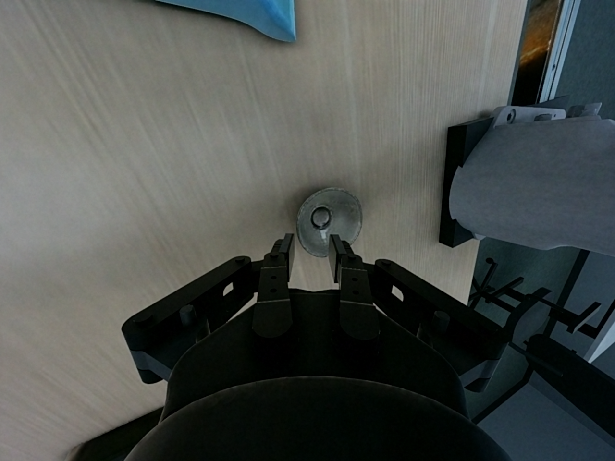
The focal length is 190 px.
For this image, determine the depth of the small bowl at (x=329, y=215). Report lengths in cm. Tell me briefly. Roughly 22.1 centimetres.
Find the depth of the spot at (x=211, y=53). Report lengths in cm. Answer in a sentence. The camera is 14.6 centimetres from the spot at (x=211, y=53).
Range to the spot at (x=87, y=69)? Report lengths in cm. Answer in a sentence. That's 12.8 centimetres.
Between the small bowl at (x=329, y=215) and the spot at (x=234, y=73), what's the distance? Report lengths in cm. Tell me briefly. Close to 15.1 centimetres.
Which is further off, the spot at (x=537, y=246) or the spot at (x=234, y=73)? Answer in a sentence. My answer is the spot at (x=537, y=246).
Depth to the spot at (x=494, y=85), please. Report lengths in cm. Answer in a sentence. That's 25.2 centimetres.
